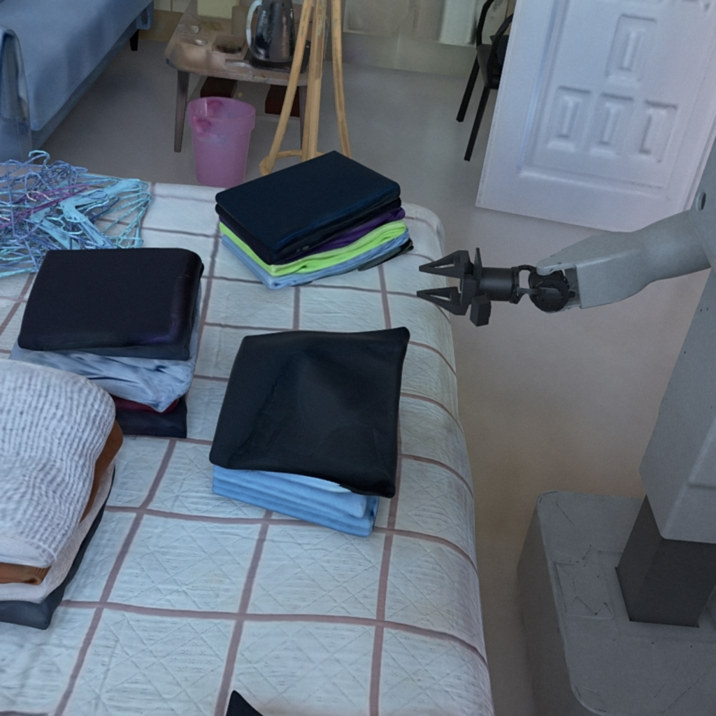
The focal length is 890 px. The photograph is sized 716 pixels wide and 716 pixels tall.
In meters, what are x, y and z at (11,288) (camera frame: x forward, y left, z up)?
(1.681, 0.651, 0.131)

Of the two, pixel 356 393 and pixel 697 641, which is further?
pixel 697 641

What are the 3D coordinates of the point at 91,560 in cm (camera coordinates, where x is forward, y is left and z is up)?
(117.0, 34.8, -26.5)

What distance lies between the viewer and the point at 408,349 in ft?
5.413

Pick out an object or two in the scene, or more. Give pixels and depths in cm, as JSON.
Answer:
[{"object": "black sweater", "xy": [337, 440], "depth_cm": 124.6}]

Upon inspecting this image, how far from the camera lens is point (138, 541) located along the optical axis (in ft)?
3.937

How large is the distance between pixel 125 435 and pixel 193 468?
13.2 cm

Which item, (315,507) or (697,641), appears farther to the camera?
(697,641)

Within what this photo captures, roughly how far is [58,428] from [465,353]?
1.631 m

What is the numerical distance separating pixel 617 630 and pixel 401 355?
0.600m

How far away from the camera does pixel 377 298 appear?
1778 mm

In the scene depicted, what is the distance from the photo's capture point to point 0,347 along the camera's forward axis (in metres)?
1.525

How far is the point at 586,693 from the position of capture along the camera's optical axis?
1.394m

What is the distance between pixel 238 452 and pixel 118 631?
0.907 feet

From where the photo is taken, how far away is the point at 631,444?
7.620 feet

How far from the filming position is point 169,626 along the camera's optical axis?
3.599ft

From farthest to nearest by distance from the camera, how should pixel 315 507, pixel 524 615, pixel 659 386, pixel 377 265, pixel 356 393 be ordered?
pixel 659 386 → pixel 377 265 → pixel 524 615 → pixel 356 393 → pixel 315 507

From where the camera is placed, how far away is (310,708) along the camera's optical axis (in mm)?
1016
